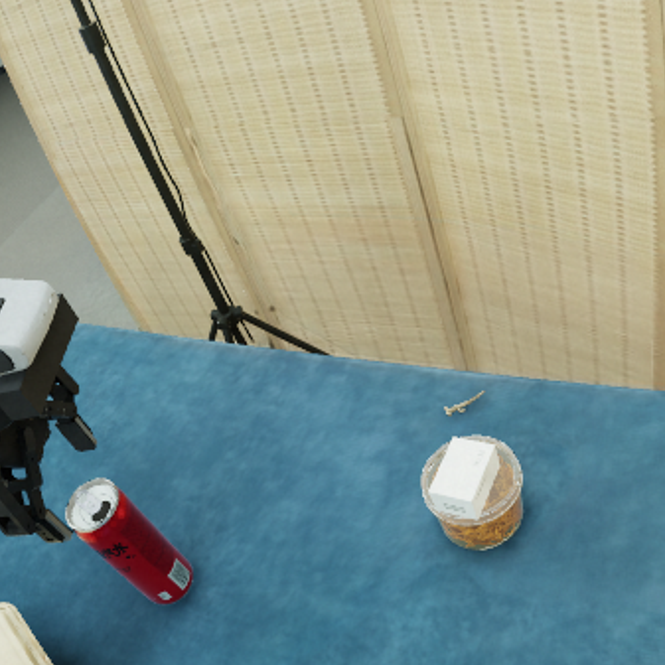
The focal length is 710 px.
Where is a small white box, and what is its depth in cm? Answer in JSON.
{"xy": [456, 486], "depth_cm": 54.1}
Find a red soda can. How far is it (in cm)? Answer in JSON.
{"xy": [107, 533], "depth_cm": 52.7}
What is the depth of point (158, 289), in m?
1.91
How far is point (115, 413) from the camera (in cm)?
83.5
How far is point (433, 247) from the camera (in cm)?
145.5
